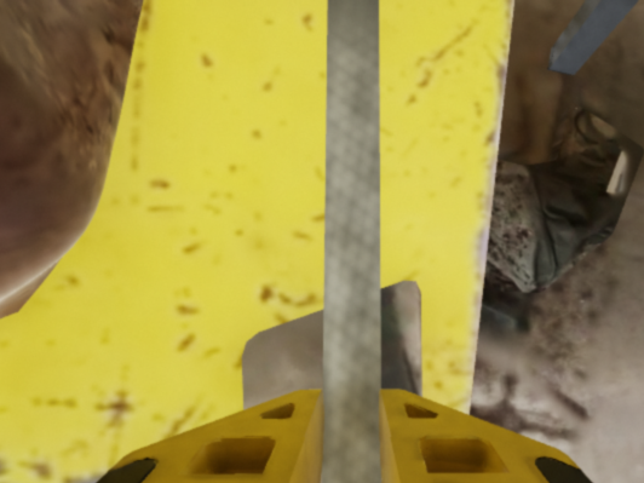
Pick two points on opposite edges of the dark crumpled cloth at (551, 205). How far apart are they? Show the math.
Physical span ≈ 30.5 cm
Opposite edges: (519, 291), (588, 111)
Span in the image = √((588 − 519)² + (291 − 111)²) = 193 px
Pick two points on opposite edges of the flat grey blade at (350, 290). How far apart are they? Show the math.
Physical span ≈ 1.2 cm
Opposite edges: (324, 290), (380, 290)
Span in the image = 380 − 324 = 56 px
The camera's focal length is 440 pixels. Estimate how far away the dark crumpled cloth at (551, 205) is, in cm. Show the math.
Distance = focal length × physical span ÷ span in the image = 440 × 30.5 ÷ 193 = 69.5 cm
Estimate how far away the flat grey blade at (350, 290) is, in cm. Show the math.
Distance = focal length × physical span ÷ span in the image = 440 × 1.2 ÷ 56 = 9.4 cm
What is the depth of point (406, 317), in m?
0.149
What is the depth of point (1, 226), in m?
0.105
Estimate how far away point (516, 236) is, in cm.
67.1
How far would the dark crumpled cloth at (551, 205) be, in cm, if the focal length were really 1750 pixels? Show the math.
Distance = focal length × physical span ÷ span in the image = 1750 × 30.5 ÷ 193 = 276.6 cm
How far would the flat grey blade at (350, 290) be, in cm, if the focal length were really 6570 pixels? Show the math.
Distance = focal length × physical span ÷ span in the image = 6570 × 1.2 ÷ 56 = 140.8 cm
